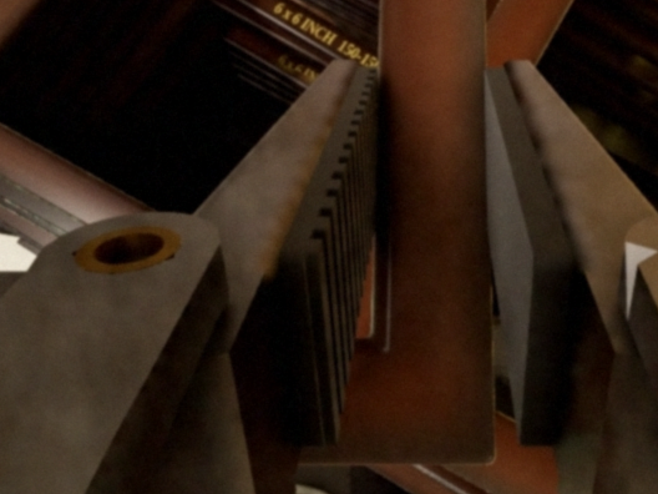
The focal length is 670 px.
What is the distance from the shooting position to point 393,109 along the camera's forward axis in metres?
0.10

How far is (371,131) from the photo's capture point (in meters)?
0.10

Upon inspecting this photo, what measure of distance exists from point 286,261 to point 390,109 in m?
0.06

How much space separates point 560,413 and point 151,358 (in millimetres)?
36

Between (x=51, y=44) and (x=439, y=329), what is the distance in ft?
0.96

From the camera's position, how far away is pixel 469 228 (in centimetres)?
9.7

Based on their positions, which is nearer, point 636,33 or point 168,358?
point 168,358

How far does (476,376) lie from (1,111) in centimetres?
29.2

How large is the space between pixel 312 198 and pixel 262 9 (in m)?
0.34

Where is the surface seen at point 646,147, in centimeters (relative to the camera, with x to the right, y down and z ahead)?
(14.7, -4.6, 29.4)

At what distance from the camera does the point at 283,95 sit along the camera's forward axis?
0.45 metres

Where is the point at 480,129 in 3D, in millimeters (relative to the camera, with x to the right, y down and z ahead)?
(23, -18, 102)

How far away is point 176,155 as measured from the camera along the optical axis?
0.46m

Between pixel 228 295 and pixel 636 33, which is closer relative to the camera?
pixel 228 295

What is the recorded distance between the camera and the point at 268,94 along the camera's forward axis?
467 mm

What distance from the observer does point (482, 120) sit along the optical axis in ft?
0.34

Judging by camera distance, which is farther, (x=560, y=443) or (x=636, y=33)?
(x=636, y=33)

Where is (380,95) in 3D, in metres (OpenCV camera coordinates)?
(0.009, -0.024, 0.107)

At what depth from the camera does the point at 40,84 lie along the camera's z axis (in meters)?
0.33

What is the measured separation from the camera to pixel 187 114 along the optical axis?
449 millimetres
